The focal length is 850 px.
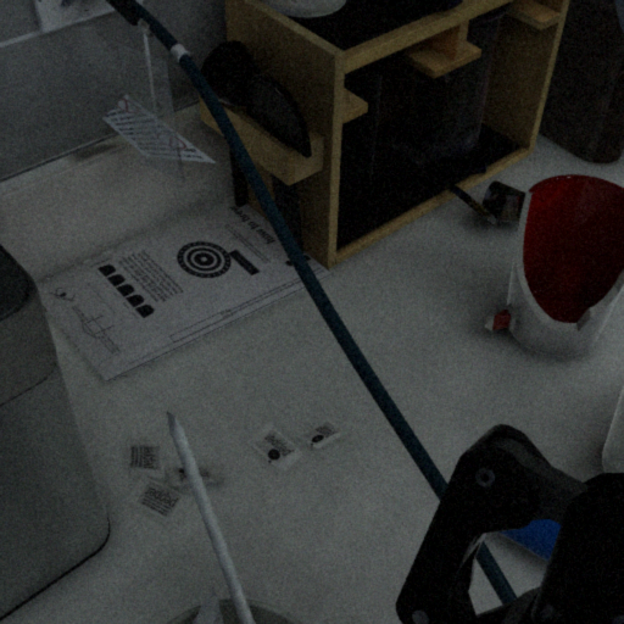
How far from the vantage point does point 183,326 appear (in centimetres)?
66.0

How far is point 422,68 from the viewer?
0.665m

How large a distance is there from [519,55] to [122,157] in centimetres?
37.0

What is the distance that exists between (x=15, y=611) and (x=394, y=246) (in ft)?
1.340

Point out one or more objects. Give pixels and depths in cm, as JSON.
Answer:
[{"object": "condiment packet", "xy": [148, 450], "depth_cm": 58.0}, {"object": "straw", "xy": [205, 514], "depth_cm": 36.3}, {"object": "power cord", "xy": [177, 53], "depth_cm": 51.9}, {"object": "printed paper", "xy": [172, 283], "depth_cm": 69.3}, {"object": "white red lined cup", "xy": [577, 218], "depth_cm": 64.1}]

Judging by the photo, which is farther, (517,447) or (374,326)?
(374,326)

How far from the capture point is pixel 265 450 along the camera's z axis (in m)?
0.582

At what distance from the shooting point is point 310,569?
524 millimetres

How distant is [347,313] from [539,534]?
235mm

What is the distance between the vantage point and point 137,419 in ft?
1.970

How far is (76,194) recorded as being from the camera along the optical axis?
666 millimetres

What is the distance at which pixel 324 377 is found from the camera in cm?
63.0

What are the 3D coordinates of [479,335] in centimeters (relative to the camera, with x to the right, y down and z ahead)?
(13.0, 1.8, 66.2)

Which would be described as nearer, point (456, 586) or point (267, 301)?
point (456, 586)

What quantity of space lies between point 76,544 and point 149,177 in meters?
0.318

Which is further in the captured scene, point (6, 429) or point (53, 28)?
point (53, 28)

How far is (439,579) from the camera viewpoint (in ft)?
0.763

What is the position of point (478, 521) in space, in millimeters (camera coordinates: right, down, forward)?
(44, 55, 224)
